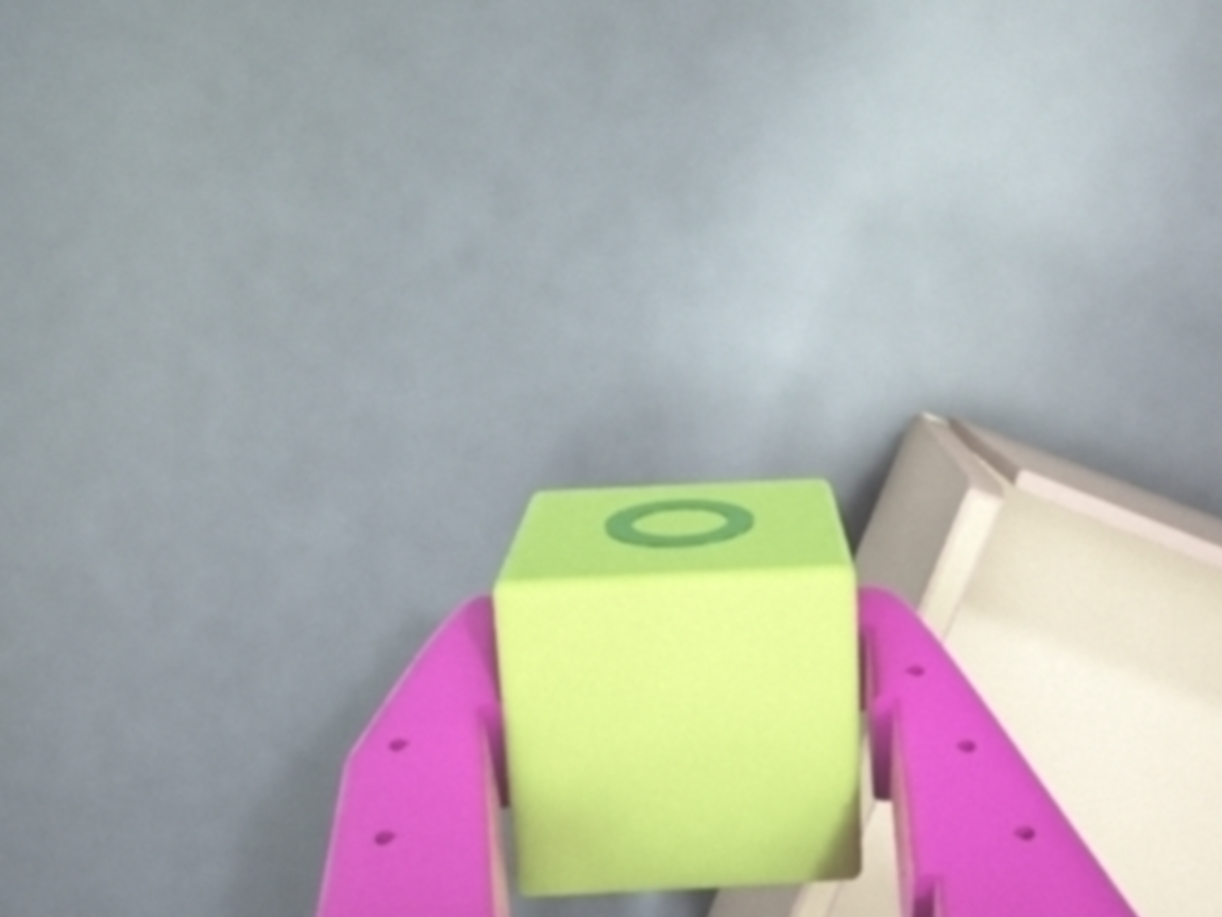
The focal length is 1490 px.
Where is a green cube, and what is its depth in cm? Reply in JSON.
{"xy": [638, 700], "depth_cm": 12.9}
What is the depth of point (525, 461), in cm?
23.2
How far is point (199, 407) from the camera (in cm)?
22.9
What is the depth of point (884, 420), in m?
0.233
